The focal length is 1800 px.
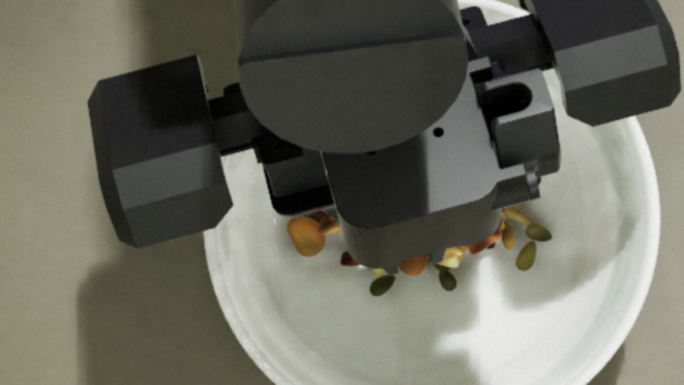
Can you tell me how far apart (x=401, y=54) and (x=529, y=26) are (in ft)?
0.481

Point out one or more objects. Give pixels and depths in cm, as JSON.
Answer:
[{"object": "seed", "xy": [520, 217], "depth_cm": 68.4}]

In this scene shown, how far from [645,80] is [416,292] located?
157 millimetres

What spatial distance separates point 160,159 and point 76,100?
0.588 feet

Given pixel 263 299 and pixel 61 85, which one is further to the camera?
pixel 61 85

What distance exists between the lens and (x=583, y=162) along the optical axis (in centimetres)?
67.9

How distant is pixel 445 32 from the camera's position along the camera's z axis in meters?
0.441

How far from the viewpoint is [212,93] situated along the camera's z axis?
727mm

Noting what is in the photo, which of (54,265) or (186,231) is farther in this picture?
(54,265)

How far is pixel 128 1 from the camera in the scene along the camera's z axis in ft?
2.421

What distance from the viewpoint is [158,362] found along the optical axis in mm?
703

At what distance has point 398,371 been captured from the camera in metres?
0.673

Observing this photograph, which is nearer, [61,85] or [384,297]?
[384,297]

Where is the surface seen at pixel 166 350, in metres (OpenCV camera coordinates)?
(-0.069, 0.062, 0.704)

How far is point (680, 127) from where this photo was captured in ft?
2.349

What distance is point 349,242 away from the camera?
52.5 cm

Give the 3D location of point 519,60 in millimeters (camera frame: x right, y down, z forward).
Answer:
(57, -43, 584)

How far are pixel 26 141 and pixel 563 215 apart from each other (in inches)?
8.54
